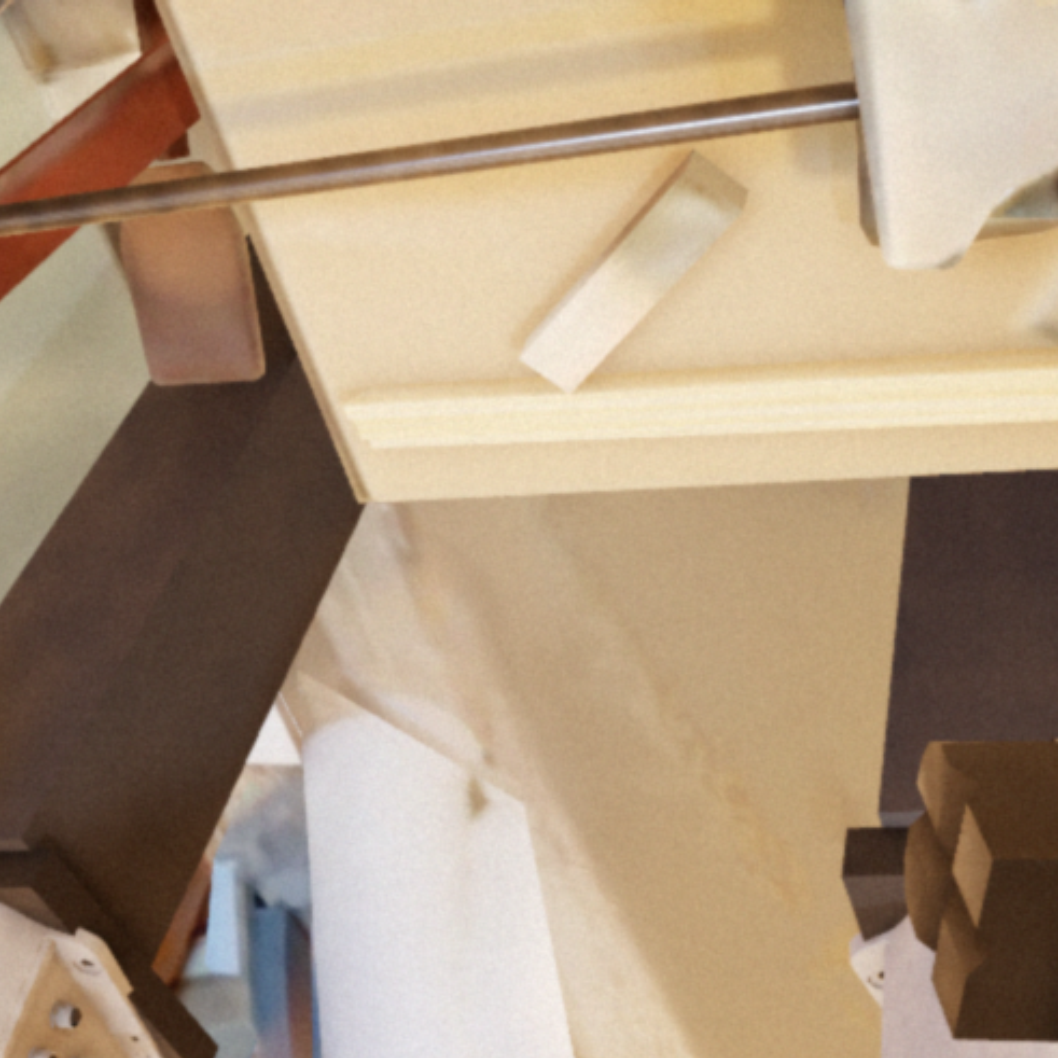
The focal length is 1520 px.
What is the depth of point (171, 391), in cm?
118.7
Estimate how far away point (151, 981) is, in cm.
91.1
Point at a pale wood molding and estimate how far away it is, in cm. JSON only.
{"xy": [716, 393], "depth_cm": 49.7}
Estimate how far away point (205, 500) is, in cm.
104.2
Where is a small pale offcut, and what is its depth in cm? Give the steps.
Pixel: (632, 263)
Endpoints: (605, 249), (661, 298)
Size in pixels = √((661 - 605)² + (298 - 249)²) = 74 px
Real size ≈ 2.3 cm
Distance = focal length × real size / size in pixels = 1520 × 2.3 / 74 = 47.2 cm
